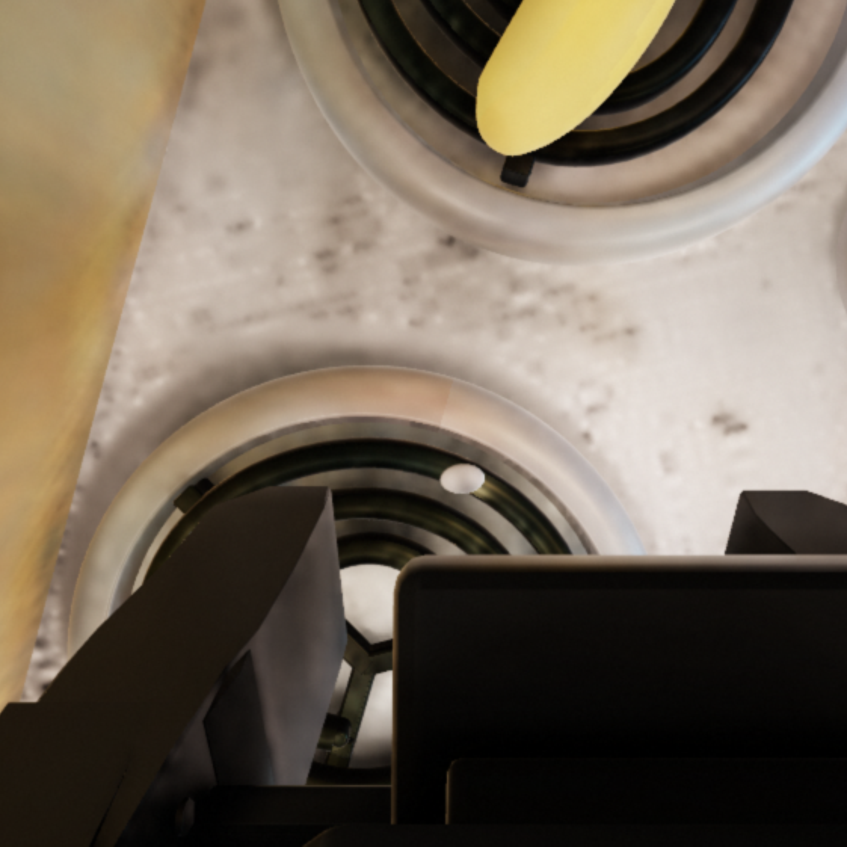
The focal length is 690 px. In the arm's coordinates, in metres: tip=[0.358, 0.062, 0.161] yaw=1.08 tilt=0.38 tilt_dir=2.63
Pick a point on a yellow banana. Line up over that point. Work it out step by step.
Yellow banana: at (575, 17)
Going straight down, the gripper lands at: (496, 467)
Error right in the image ≈ 0.009 m
Error up in the image ≈ 0.080 m
Image right, in the arm's axes = (cos(yaw), sin(yaw)) = (cos(1.08), sin(1.08)) = (0.471, 0.882)
Image up, in the arm's axes = (-sin(yaw), cos(yaw)) = (-0.882, 0.471)
Move = error right * image right + error up * image up = 0.009 * (0.471, 0.882) + 0.080 * (-0.882, 0.471) = (-0.066, 0.046) m
Goal = tip + move = (0.358, 0.062) + (-0.066, 0.046) = (0.292, 0.108) m
Distance to move = sqrt((-0.066)^2 + 0.046^2) = 0.080 m
Lined up before moving (within 0.02 m)? 0.080 >= 0.02, so no
